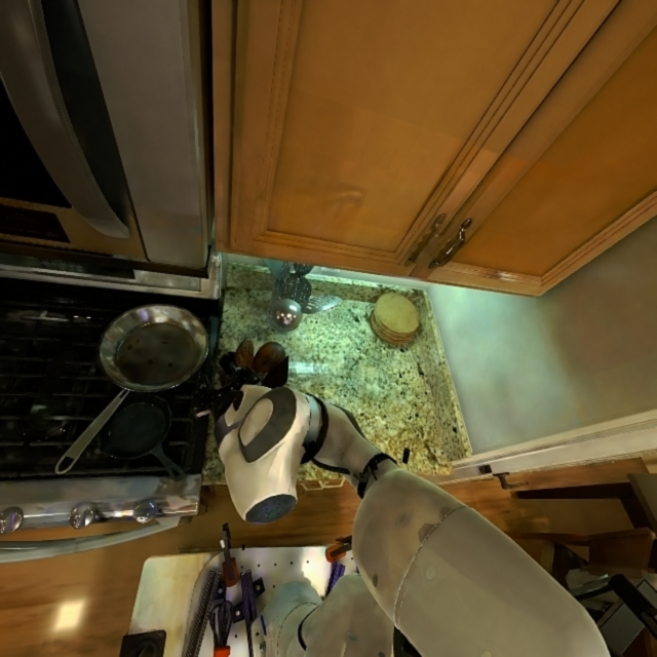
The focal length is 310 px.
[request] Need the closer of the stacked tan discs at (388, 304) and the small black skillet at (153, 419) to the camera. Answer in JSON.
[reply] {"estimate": "small black skillet"}
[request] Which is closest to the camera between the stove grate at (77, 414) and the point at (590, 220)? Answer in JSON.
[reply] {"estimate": "point at (590, 220)"}
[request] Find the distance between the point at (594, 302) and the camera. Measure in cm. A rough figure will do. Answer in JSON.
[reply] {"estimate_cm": 65}
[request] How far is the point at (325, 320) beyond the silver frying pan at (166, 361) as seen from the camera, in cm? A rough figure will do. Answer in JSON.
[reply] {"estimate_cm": 26}
